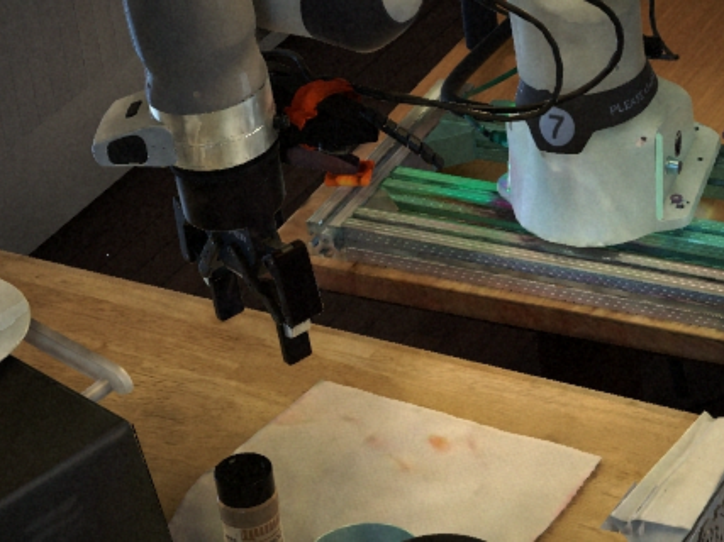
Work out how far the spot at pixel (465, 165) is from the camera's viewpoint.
9.8 feet.
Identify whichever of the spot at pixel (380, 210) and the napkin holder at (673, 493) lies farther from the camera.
The spot at pixel (380, 210).
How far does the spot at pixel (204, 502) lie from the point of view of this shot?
8.1 feet.
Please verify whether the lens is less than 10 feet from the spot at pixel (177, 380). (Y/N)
Y.
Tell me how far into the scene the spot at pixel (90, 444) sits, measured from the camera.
7.3 feet.
